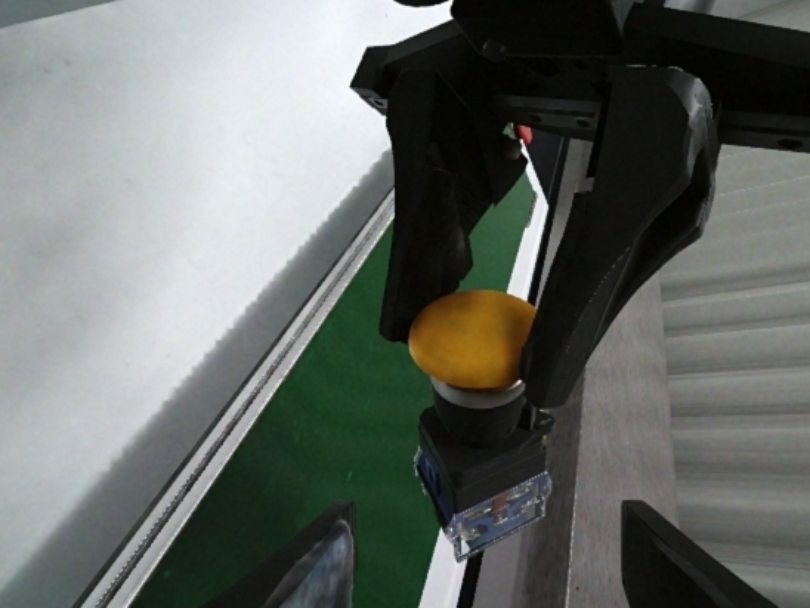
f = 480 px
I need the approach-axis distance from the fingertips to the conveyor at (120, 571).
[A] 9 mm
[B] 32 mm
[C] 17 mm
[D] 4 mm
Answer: B
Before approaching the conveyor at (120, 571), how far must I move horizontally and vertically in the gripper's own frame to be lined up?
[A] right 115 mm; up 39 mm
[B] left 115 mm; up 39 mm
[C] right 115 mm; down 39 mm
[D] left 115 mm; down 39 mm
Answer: D
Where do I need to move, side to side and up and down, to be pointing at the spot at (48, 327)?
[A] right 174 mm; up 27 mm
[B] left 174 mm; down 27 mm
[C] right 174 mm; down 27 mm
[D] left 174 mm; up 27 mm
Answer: D
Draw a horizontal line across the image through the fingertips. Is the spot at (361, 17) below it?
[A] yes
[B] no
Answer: B
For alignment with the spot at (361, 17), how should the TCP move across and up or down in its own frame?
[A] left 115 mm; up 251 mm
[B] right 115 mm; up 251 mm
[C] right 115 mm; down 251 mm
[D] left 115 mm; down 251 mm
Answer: A
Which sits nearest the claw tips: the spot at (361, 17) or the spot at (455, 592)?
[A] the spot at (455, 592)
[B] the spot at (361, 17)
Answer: A
